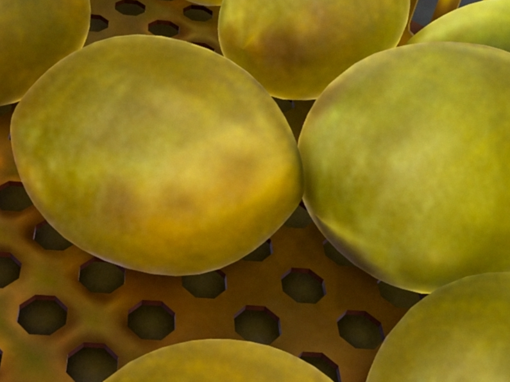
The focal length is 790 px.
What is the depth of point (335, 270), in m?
0.22
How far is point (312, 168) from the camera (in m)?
0.19
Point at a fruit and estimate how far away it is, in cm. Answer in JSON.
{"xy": [206, 131], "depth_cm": 17.2}
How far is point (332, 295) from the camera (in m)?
0.21
